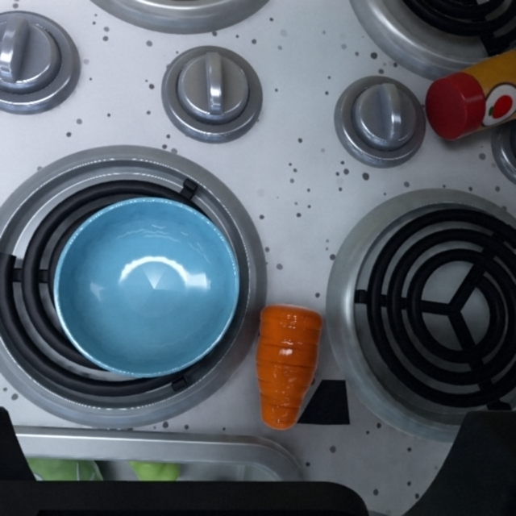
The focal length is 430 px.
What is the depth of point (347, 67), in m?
0.250
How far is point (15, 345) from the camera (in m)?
0.187
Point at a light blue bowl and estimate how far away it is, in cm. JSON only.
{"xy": [147, 285], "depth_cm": 19.5}
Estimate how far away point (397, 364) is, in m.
0.213
